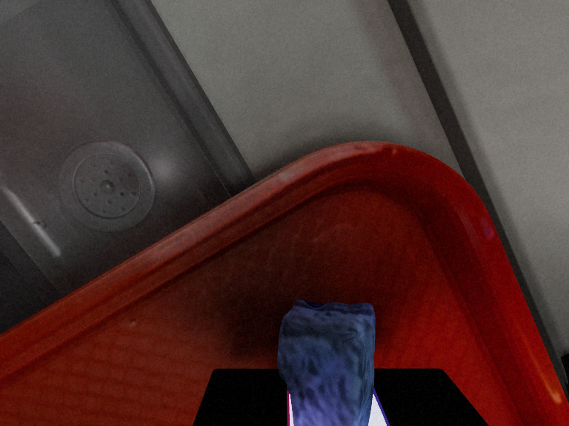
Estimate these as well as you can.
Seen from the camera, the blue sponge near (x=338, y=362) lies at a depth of 6.7 centimeters.
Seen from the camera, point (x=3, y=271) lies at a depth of 14.9 centimeters.
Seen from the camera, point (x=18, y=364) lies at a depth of 9.1 centimeters.
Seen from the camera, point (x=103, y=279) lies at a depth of 8.5 centimeters.
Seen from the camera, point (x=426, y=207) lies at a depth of 10.1 centimeters.
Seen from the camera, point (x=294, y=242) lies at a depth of 10.6 centimeters.
